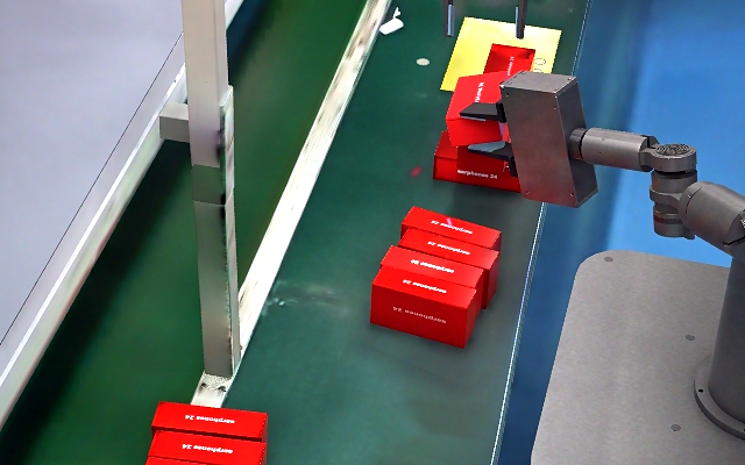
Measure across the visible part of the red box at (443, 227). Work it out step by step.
Actual span ≈ 12.7 cm
Endpoints: (401, 222), (501, 235)
Span in the image = √((501 − 401)² + (235 − 222)²) = 101 px
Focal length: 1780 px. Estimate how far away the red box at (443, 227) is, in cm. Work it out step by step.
Distance from the camera = focal length × actual span / span in the image = 1780 × 12.7 / 101 = 223.8 cm
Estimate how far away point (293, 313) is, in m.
2.209
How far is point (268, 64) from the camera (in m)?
2.677
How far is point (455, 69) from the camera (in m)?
2.667
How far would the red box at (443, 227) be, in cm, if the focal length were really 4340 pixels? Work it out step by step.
Distance from the camera = focal length × actual span / span in the image = 4340 × 12.7 / 101 = 545.7 cm
